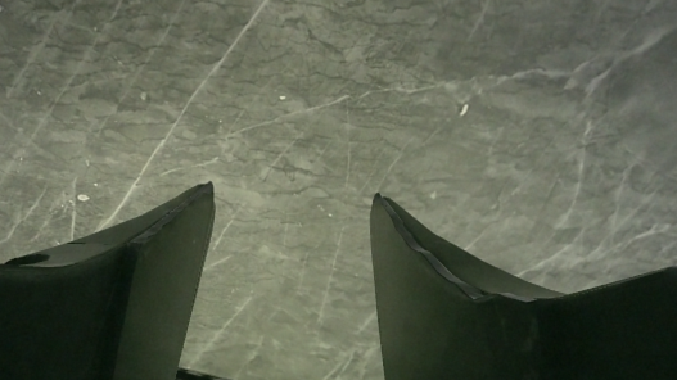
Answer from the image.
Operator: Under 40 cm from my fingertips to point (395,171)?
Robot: Yes.
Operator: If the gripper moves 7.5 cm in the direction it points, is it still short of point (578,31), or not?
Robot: Yes.
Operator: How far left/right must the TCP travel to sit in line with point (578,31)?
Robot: Right by 18.0 cm.
